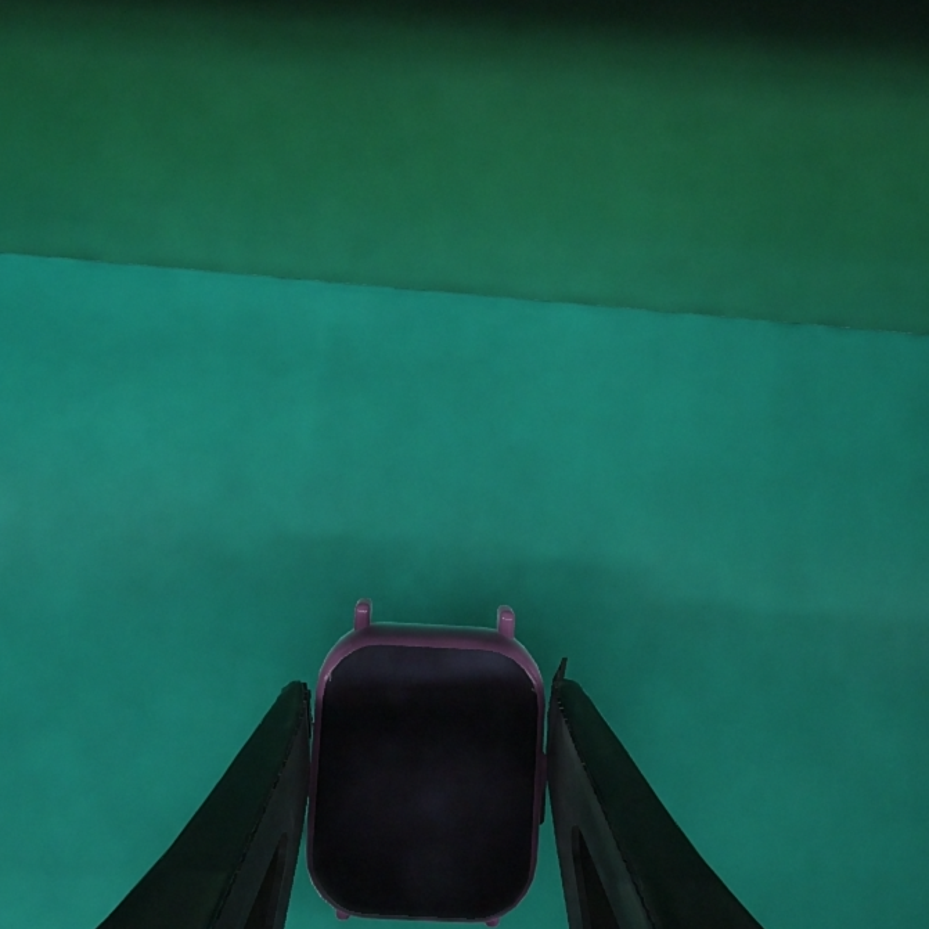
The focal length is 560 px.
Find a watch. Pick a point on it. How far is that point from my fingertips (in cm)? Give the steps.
Where the fingertips would meet: at (430, 703), depth ≈ 9.6 cm
Watch: at (398, 727), depth ≈ 8.8 cm
Ahead = object depth - fingertip depth = 8.8 - 9.6 = -0.8 cm
Right of the fingertips ≈ -0.5 cm
Down from the fingertips ≈ 0.0 cm
Total distance = √(ahead² + right² + down²) = √((-0.8)² + (-0.5)² + 0.0²) = 0.9 cm
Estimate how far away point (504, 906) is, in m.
0.087
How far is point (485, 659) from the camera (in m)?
0.089
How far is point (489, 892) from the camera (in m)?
0.087
